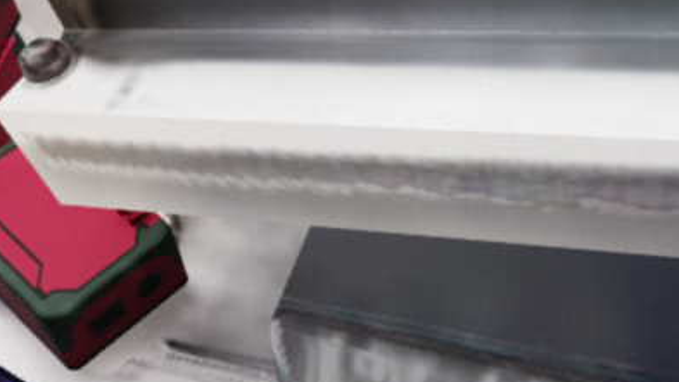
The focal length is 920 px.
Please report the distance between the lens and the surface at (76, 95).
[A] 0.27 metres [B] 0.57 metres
[A]
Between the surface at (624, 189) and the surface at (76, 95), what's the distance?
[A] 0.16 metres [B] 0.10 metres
[A]
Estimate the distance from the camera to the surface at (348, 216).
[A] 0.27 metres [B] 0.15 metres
[A]
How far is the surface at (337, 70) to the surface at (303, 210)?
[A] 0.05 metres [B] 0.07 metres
[A]
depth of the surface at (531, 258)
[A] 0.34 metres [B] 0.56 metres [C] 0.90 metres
[A]
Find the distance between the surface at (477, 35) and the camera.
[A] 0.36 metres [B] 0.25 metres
[B]
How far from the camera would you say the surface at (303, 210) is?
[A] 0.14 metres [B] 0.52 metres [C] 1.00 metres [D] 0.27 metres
[D]
